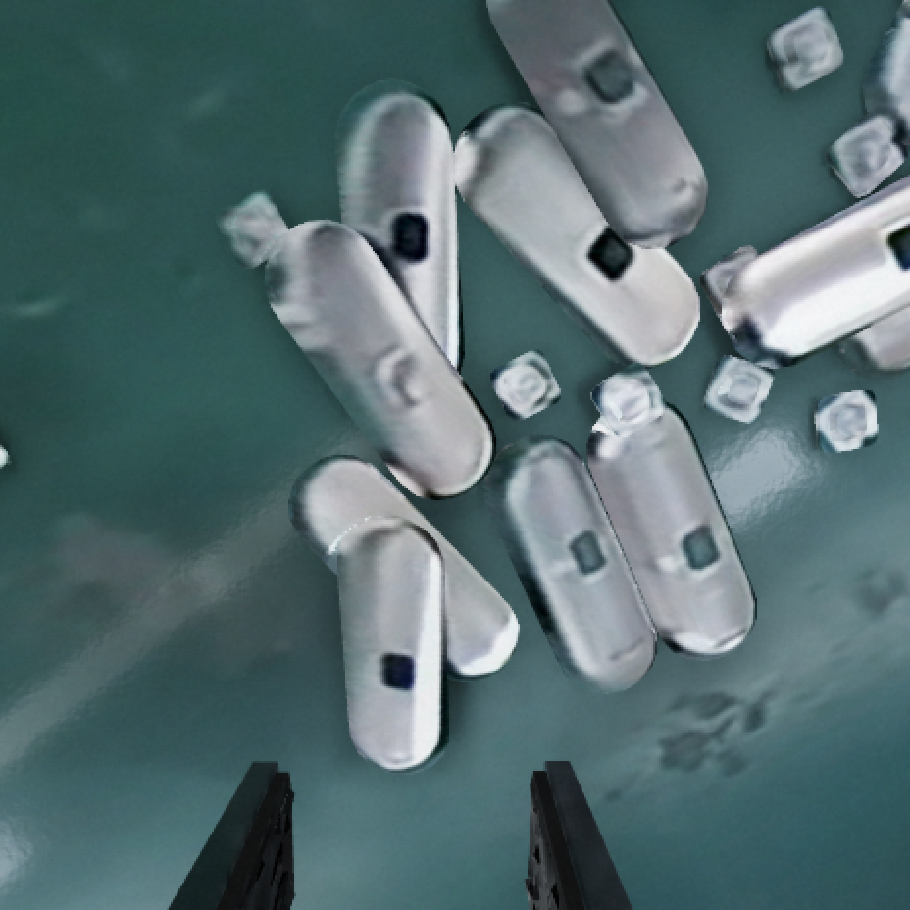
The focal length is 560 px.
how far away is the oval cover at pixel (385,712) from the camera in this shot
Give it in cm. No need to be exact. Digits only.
11
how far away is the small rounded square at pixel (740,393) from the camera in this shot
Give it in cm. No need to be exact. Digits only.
10
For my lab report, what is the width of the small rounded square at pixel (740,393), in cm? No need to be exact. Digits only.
1
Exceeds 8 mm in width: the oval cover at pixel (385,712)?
yes
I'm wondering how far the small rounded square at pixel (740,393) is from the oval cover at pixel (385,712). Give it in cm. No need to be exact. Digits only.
9
